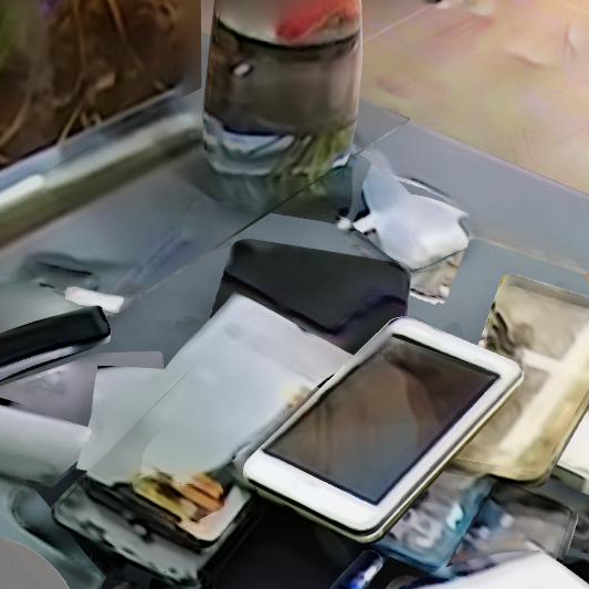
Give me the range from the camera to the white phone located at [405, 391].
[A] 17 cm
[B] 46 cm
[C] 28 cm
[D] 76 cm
D
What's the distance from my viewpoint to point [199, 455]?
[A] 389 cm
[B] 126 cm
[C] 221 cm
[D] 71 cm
D
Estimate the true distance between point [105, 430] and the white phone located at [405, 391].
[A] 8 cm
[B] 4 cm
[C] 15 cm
C
